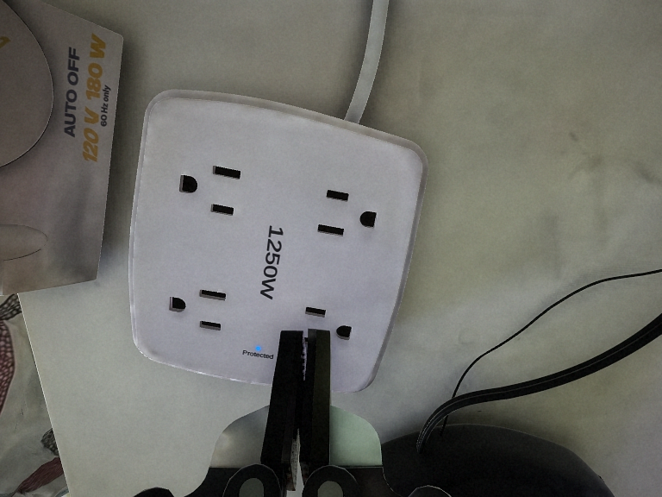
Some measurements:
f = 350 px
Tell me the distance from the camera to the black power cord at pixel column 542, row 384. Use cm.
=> 14.9
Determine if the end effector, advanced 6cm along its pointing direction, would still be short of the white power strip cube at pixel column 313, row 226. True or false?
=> false
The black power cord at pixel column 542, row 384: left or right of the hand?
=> right
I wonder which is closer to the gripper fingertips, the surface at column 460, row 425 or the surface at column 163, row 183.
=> surface at column 163, row 183
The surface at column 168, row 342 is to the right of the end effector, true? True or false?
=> false
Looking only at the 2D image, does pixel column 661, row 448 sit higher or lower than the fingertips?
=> lower
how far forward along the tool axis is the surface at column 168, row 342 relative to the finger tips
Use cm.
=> 1.4
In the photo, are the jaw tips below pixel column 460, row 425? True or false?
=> false
